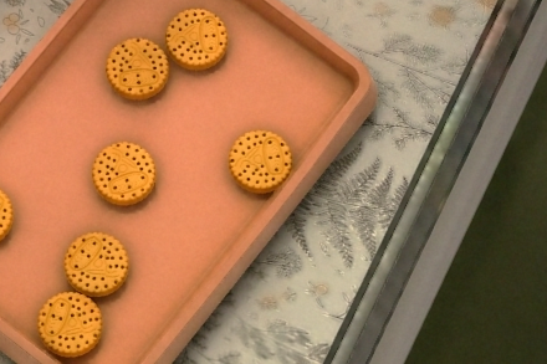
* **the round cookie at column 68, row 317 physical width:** 0.05m
